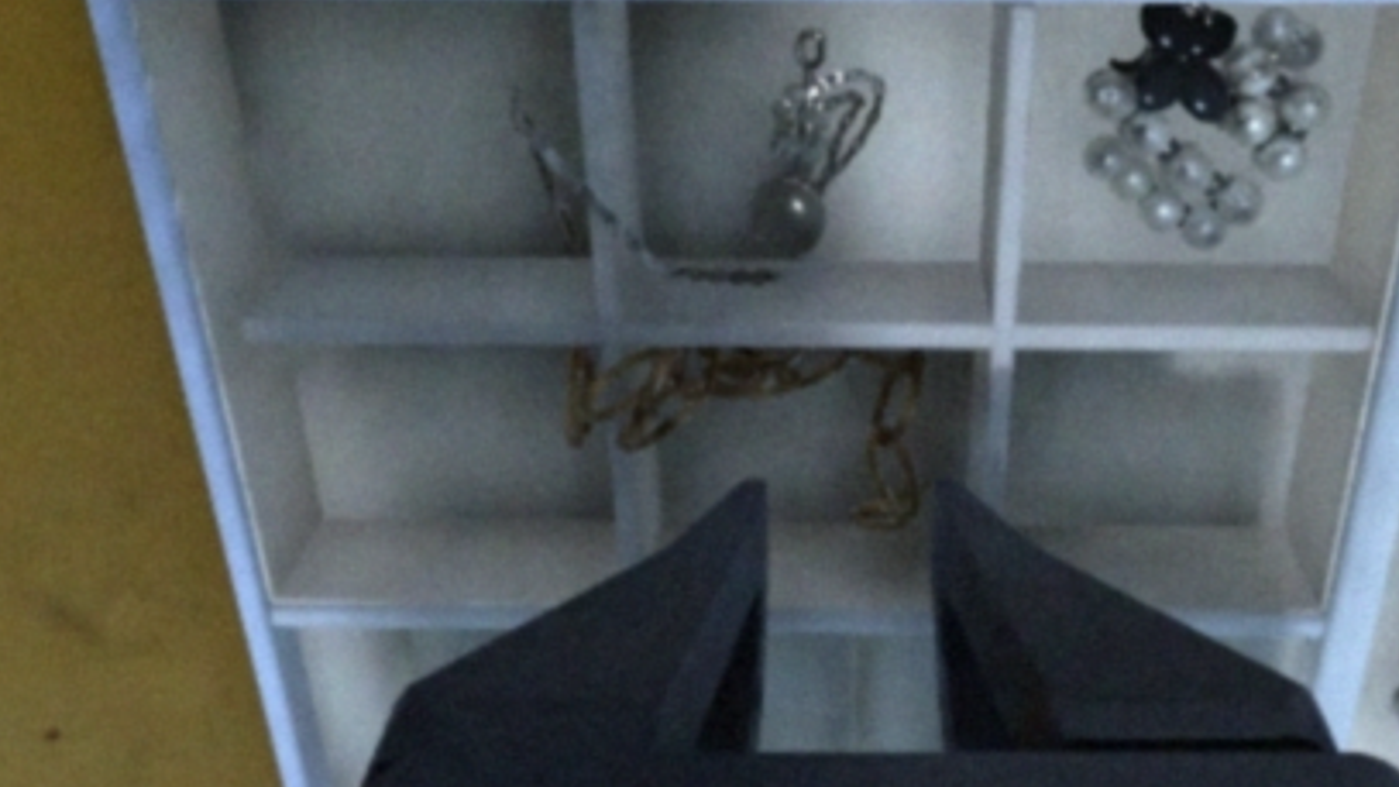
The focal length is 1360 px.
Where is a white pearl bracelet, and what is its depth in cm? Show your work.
Location: (1273, 46)
Endpoints: (1137, 216), (1277, 6)
Size in the image = √((1277 − 1137)² + (216 − 6)²) = 252 px
Actual size ≈ 3.0 cm
Depth = focal length × actual size ÷ size in the image = 1360 × 3.0 ÷ 252 = 16.2 cm
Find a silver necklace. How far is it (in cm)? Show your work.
Location: (771, 221)
Endpoints: (770, 252), (840, 72)
Size in the image = √((840 − 770)² + (252 − 72)²) = 193 px
Actual size ≈ 2.4 cm
Depth = focal length × actual size ÷ size in the image = 1360 × 2.4 ÷ 193 = 16.9 cm
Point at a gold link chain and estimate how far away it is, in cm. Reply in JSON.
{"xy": [582, 410], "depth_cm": 16.0}
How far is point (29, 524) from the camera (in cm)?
20.4
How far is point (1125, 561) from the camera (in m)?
0.190
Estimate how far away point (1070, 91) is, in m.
0.168
